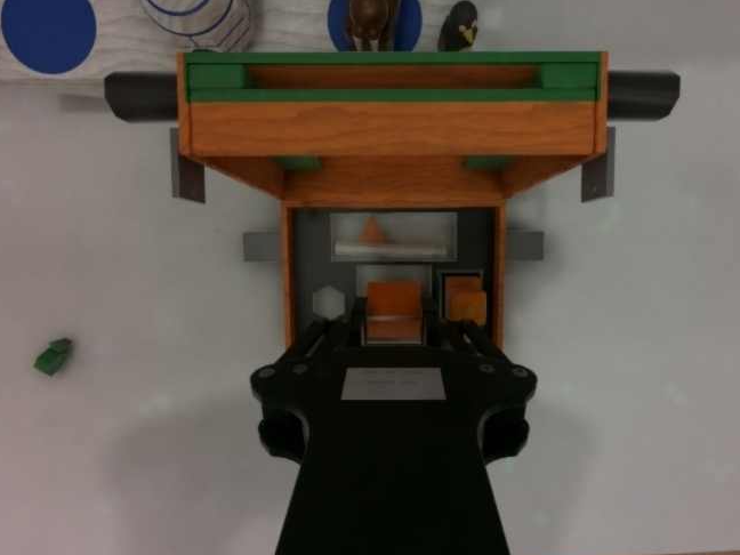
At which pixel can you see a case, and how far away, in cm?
[488, 119], 9.5 cm

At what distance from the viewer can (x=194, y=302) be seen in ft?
0.723

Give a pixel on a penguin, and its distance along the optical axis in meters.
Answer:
(461, 21), 0.130 meters

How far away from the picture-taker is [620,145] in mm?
193

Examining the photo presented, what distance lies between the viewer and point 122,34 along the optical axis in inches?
6.49

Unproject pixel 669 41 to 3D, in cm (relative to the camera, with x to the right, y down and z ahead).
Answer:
(16.8, -13.2, 18.5)

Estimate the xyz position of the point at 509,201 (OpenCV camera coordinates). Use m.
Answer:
(0.082, -0.044, 0.201)

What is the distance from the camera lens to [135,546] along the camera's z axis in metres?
0.240

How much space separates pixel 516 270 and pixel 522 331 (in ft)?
0.123

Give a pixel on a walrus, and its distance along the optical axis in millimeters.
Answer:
[367, 24], 134 millimeters

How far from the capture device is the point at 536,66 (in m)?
0.096

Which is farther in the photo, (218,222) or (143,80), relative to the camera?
(218,222)

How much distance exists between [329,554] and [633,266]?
218 mm

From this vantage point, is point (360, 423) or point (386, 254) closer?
point (360, 423)

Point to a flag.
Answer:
(367, 248)

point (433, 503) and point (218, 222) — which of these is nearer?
point (433, 503)

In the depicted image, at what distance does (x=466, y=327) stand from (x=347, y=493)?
0.086 metres

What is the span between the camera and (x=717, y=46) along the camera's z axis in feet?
0.602

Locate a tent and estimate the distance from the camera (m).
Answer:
[386, 307], 0.176 m

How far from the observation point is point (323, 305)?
0.210 metres

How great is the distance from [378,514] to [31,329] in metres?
0.257

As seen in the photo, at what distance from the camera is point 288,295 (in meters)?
0.195
